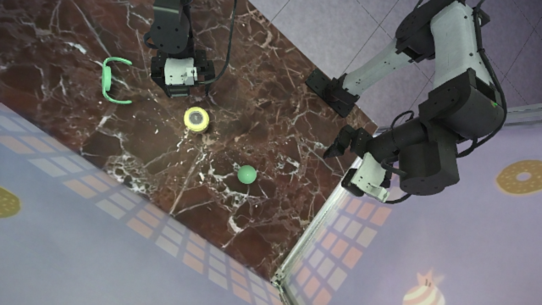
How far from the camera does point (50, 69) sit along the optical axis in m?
0.64

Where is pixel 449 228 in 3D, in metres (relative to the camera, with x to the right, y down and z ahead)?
(0.405, 0.172, 0.535)

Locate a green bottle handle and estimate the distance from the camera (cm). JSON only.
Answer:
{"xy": [107, 82], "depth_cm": 62.8}

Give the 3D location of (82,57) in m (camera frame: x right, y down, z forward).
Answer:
(-0.529, -0.267, 0.661)

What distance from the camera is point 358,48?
173.7cm

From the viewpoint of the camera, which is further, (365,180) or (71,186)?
(71,186)

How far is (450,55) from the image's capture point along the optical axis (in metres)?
0.37

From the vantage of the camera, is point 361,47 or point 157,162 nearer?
point 157,162

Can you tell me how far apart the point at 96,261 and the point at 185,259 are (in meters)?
0.23

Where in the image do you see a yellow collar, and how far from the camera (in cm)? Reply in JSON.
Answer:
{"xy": [203, 111], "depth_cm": 62.0}

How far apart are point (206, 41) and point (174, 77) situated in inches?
13.98

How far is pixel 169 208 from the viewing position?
2.362ft

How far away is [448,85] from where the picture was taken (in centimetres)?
34.0

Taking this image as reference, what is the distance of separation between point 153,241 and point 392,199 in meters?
0.68

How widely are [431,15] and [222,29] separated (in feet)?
1.88

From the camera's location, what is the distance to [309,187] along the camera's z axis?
2.743 feet

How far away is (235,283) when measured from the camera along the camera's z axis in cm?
64.3

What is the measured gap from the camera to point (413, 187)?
35.4cm
